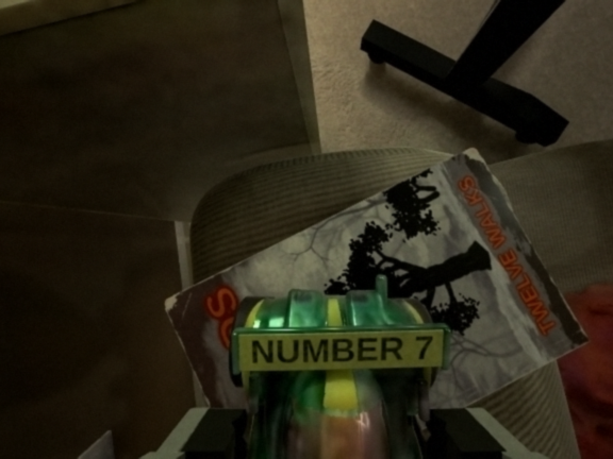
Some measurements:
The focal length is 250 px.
Question: which of the point at (x=77, y=38) and the point at (x=172, y=139) does the camera see from farther away
Answer: The point at (x=172, y=139)

Question: Please estimate how far the point at (x=463, y=367) lies from the point at (x=77, y=38). Round it. Write numbers in words.
Answer: Nine inches

Question: How far do you reckon the point at (x=183, y=397) is from the point at (x=476, y=16)? Round it. Write numbers in words.
Answer: Fifty-nine inches

Question: What distance separates the point at (x=354, y=5) from the camera? Round it. Write numbers in words.
Answer: Thirty-three inches

Question: Which of the point at (x=476, y=16) and the point at (x=45, y=49) is at the front, depth-wise?
Answer: The point at (x=45, y=49)

Question: Check: the point at (x=183, y=397) nearer than 20 inches to camera?
Answer: No

Question: Find the depth of the point at (x=463, y=367). Round it. Write numbers in words.
Answer: Four inches

Question: How much distance lies between the point at (x=354, y=5) and the point at (x=172, y=139), point to point? Round it. Write numbers in words.
Answer: Thirty-eight inches

